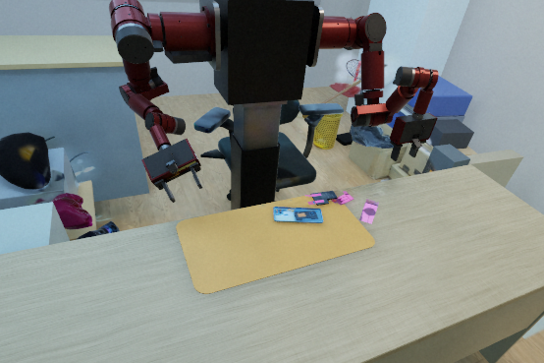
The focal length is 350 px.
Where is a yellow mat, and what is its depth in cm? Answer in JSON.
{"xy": [224, 254], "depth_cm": 99.7}
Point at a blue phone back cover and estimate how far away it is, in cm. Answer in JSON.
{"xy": [288, 215], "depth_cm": 114.9}
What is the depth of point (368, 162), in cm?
274.5
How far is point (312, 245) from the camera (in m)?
1.063
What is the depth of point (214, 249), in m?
1.008
